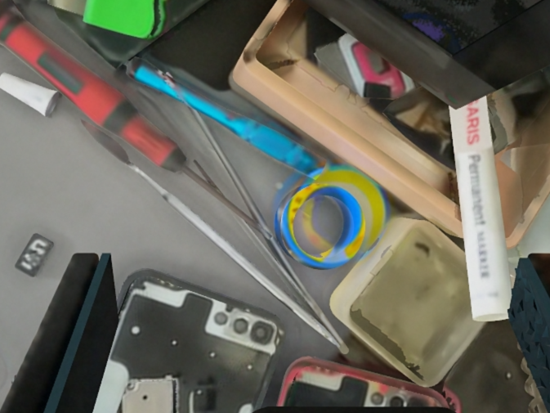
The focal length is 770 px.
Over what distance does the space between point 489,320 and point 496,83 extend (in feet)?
0.28

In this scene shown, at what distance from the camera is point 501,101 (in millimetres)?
329

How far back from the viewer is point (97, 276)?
0.17 metres

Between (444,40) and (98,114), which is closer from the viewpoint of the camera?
(444,40)

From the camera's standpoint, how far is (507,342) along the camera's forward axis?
1.131 ft

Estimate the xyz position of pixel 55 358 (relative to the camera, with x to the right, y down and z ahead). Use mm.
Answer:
(-42, 29, 148)

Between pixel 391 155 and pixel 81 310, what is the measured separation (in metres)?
0.20

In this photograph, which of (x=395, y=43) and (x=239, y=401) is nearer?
(x=395, y=43)

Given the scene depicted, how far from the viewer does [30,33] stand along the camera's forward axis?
0.971 ft

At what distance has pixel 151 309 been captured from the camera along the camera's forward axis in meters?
0.32

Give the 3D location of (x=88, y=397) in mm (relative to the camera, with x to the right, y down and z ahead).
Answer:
(-38, 39, 160)

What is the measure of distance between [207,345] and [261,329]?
2.4cm

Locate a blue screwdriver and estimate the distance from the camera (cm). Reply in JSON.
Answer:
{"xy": [242, 127], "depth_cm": 31.7}

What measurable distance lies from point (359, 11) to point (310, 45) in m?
0.08

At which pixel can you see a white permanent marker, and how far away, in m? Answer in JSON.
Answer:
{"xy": [483, 168], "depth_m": 0.282}

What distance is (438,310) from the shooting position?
33.9 cm

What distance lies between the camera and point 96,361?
16.6 cm

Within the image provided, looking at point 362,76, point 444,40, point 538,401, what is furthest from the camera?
point 362,76

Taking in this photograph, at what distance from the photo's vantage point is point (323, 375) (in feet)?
1.09
